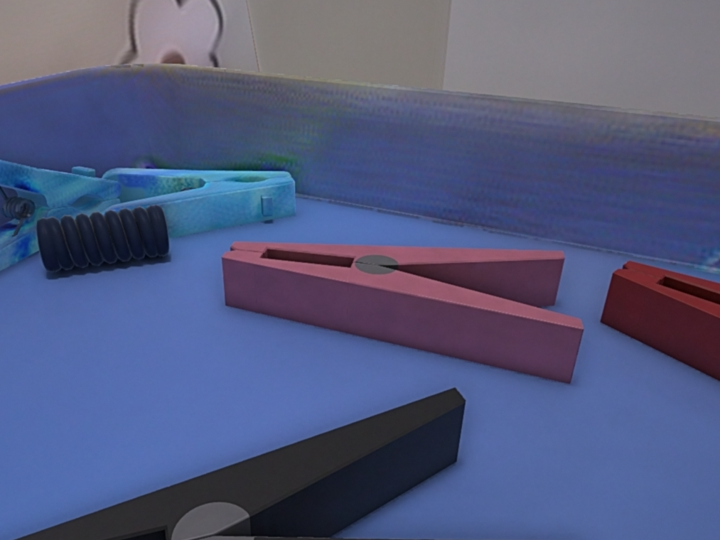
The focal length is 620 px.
In this photo, of the pink peg at [278, 279] and the spot at [12, 241], the more distant one is the spot at [12, 241].
In this photo, of the spot at [165, 369] and the spot at [613, 207], the more distant one is the spot at [613, 207].
In this photo, of the spot at [33, 175] and the spot at [309, 389], the more distant one is the spot at [33, 175].
Along the camera's viewing axis, the blue clip at [0, 251] is 0.14 m out.
The depth of the red peg at [639, 298] is 0.12 m.
